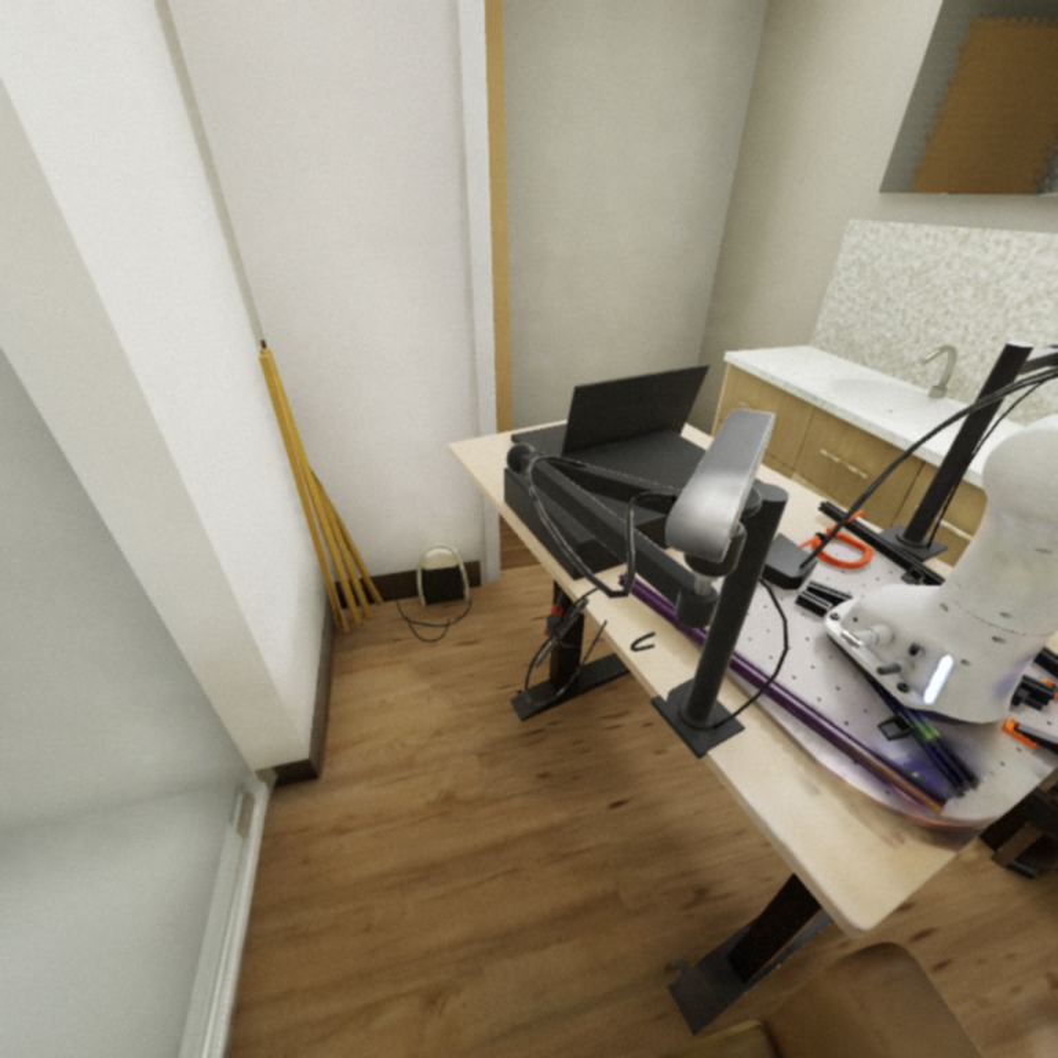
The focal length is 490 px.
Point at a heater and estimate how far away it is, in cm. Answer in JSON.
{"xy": [445, 565], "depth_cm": 187.7}
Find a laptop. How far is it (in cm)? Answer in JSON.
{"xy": [613, 423], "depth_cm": 111.3}
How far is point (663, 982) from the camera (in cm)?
104.2
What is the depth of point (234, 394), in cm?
115.8
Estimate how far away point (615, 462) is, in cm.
107.1
